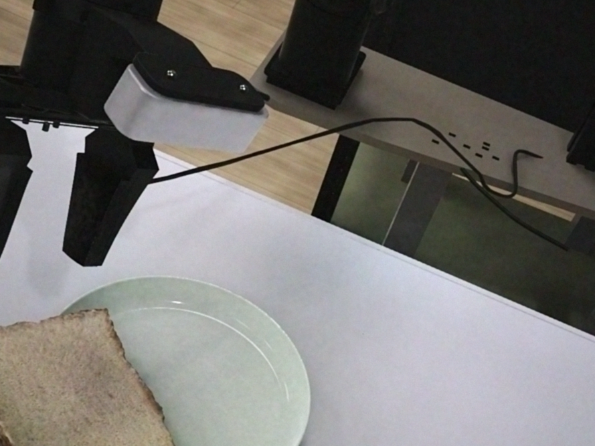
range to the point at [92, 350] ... 25 inches
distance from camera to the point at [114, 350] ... 25 inches
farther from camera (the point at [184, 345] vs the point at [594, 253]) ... The point at [594, 253]
